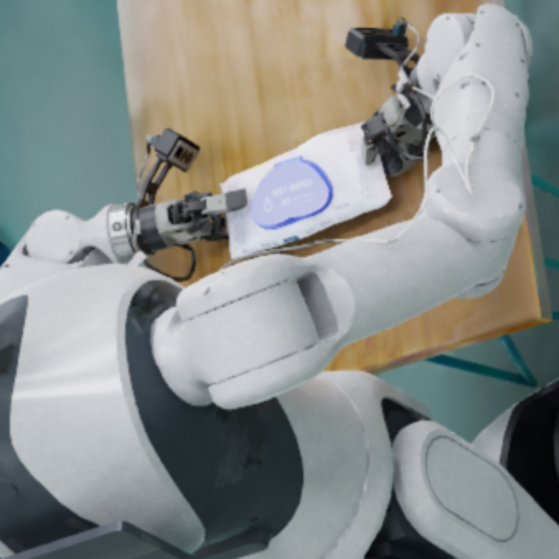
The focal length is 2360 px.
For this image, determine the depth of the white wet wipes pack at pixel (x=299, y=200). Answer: roughly 2.8 m
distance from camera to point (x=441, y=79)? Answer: roughly 2.6 m
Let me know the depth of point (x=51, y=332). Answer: roughly 2.2 m
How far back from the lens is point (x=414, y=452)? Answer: roughly 2.6 m
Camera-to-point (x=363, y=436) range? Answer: roughly 2.5 m
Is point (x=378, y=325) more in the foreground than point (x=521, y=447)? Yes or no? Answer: yes
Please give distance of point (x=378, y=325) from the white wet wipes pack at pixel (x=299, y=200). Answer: roughly 0.6 m
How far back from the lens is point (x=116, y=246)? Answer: roughly 2.9 m
